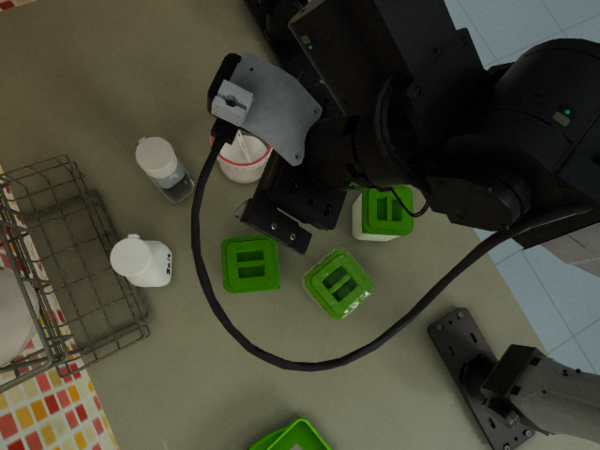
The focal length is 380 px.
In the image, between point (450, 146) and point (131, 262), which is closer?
point (450, 146)

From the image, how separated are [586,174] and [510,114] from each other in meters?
0.036

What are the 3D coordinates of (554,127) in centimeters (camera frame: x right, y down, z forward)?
(9.8, -3.7, 14.7)

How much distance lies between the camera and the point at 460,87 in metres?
0.193

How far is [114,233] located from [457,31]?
0.507 m

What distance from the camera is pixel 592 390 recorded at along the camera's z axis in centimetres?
33.1

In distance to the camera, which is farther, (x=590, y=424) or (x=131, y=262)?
(x=131, y=262)

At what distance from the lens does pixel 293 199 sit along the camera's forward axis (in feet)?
0.926

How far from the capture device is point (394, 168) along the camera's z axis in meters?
0.188

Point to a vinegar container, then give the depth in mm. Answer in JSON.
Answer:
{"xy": [342, 285], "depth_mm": 485}

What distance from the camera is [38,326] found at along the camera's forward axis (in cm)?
24.9

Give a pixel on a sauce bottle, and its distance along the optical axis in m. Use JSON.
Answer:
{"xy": [180, 176], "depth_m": 0.502}

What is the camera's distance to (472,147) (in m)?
0.161

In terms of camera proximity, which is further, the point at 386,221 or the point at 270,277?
the point at 386,221

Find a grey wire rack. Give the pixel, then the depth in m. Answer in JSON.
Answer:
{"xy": [45, 341], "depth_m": 0.248}

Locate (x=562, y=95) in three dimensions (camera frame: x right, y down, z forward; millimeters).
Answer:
(104, -52, 151)

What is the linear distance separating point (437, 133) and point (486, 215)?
0.050 meters

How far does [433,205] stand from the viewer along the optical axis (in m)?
0.204

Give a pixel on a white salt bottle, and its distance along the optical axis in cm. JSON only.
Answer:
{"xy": [160, 268], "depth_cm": 48.2}

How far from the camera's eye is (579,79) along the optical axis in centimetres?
15.3

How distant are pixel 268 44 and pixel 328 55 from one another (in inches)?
19.22
